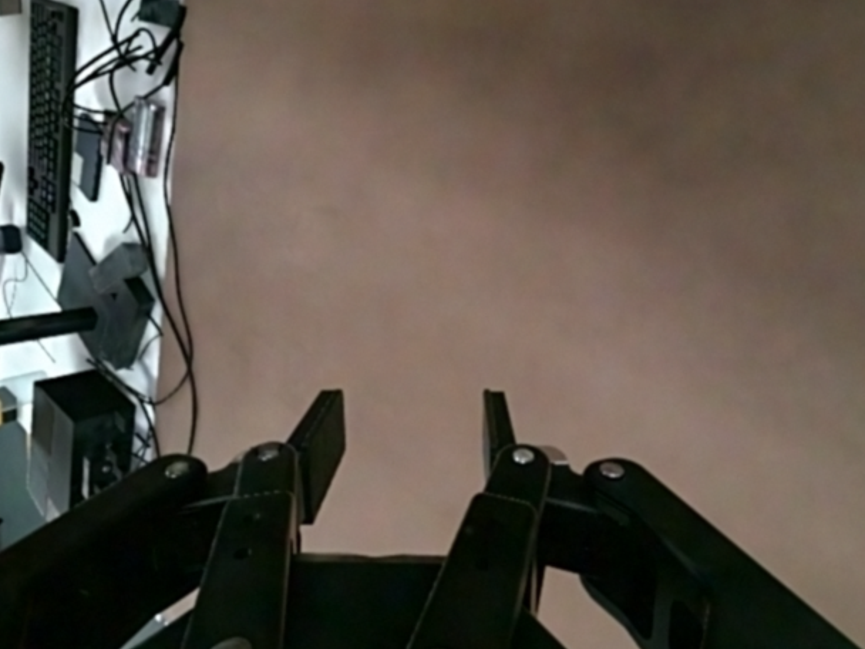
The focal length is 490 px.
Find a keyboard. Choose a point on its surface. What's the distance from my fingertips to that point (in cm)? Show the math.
Where the fingertips would meet: pixel (414, 417), depth ≈ 16.0 cm
Keyboard: pixel (43, 54), depth ≈ 80.2 cm
Forward = object depth − fingertip depth = 80.2 − 16.0 = 64.2 cm
Right of the fingertips ≈ -64.6 cm
Down from the fingertips ≈ -39.6 cm
Total distance = √(forward² + right² + down²) = √(64.2² + (-64.6)² + (-39.6)²) = 99.3 cm
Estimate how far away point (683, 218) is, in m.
0.336
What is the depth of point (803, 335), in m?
0.307
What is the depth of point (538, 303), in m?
0.400
